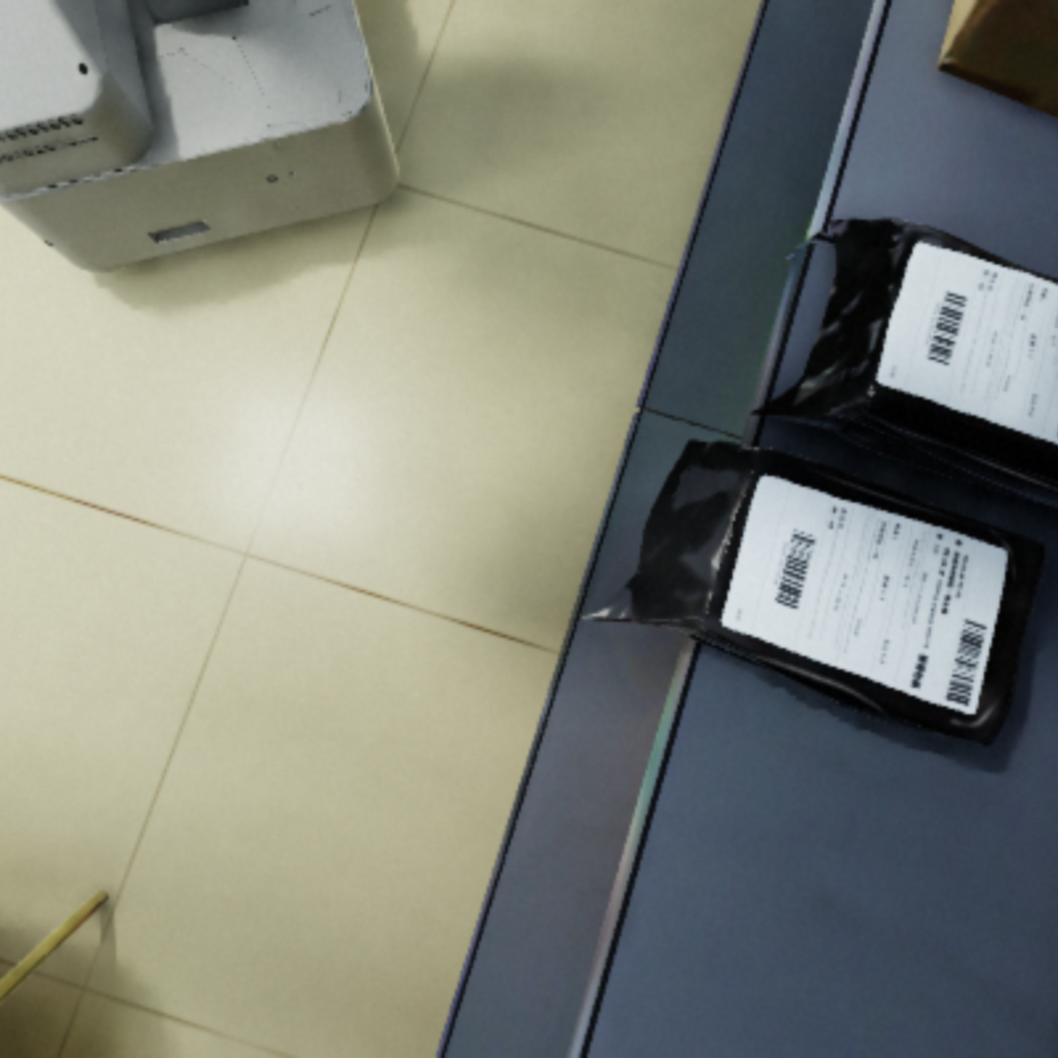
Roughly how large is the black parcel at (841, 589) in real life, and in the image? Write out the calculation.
Physical size ≈ 22.8 cm
Edge pixels: (648, 521), (1023, 653)
Size in the image = √((1023 - 648)² + (653 - 521)²) = 398 px
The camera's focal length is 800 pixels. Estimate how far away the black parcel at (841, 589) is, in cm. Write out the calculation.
Depth = focal length · physical size / size in the image = 800 · 22.8 / 398 = 45.8 cm
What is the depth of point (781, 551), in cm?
46.6
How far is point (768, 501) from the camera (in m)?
0.47
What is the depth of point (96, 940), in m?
1.07
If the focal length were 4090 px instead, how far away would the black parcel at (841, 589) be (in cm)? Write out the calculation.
Depth = focal length · physical size / size in the image = 4090 · 22.8 / 398 = 234.3 cm
